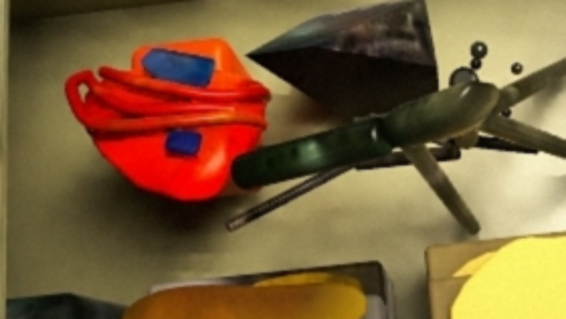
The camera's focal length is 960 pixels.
what is distance of the small tripod at <324, 152> to the camera
In mm, please.
Answer: 394 mm
What distance is pixel <235, 164> from the camera at? In mm, please.
Answer: 424 mm
What's the length of the vector from the black wedge at <318, 59> to pixel <172, 261>? In mm, please.
Answer: 183 mm
How far would I have to move to get from the small tripod at <324, 152> to pixel <81, 130> in a straight line? In mm, please.
Answer: 287 mm
From this vantage point, how far off is the black wedge at <318, 59>? In mm, please.
Answer: 495 mm
Depth of pixel <81, 130> minus depth of pixel <292, 43>? In mm, please.
Answer: 157 mm
